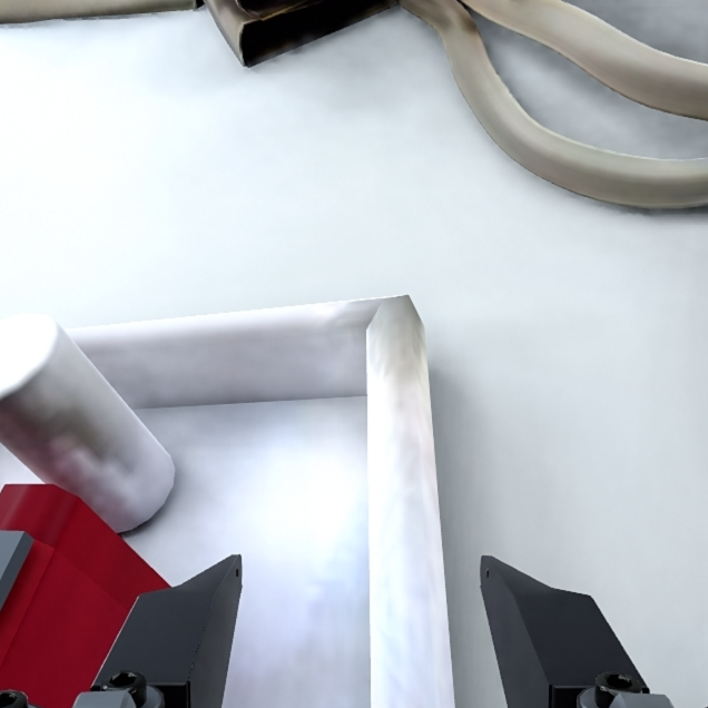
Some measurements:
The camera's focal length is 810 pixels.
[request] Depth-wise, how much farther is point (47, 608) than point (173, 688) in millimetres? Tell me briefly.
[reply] Relative to point (173, 688), point (47, 608) is further back by 85 millimetres.
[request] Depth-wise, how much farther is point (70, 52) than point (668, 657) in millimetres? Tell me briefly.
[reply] Relative to point (668, 657), point (70, 52) is further back by 400 millimetres.
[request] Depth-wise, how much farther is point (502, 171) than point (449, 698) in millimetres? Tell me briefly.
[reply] Relative to point (449, 698), point (502, 171) is further back by 156 millimetres.
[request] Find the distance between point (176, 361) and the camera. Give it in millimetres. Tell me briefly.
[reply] In this image, the depth of point (176, 361) is roughly 293 millimetres.
